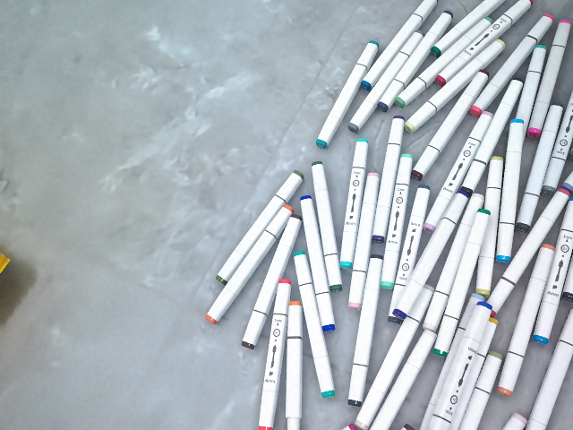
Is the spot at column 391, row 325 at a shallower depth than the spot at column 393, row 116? yes
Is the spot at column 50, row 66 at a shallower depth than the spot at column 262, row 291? no
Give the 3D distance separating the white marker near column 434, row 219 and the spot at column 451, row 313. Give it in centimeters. 10.1 cm
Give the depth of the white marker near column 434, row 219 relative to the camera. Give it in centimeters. 61.1 cm
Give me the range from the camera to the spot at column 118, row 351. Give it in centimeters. 64.2 cm
